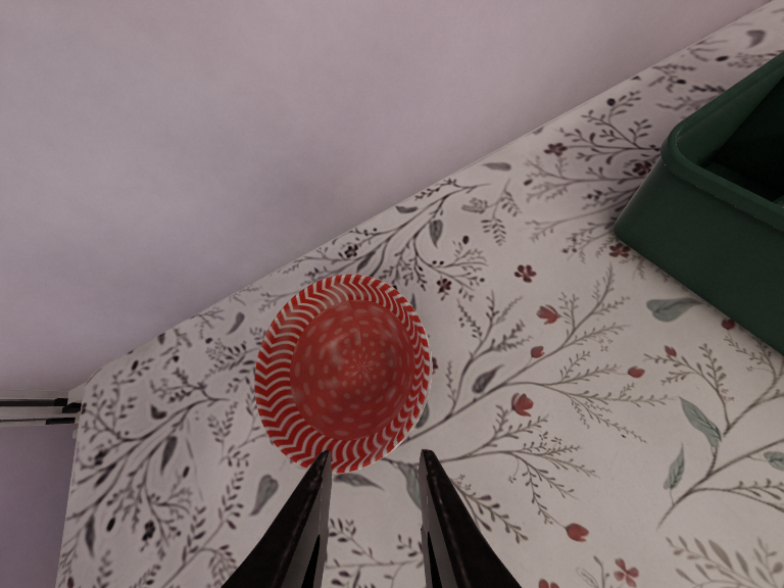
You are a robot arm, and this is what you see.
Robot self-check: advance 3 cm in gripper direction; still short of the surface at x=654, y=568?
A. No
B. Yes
A
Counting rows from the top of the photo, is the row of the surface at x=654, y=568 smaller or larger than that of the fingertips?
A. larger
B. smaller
A
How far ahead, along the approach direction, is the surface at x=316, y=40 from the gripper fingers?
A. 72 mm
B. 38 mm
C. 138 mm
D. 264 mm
C
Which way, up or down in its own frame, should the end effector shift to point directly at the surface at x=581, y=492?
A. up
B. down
B
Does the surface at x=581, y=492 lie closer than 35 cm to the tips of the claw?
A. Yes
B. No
A
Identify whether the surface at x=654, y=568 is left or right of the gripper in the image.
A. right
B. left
A
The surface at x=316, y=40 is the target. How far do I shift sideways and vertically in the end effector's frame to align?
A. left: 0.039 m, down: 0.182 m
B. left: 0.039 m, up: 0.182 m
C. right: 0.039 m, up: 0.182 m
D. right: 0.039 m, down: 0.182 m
B
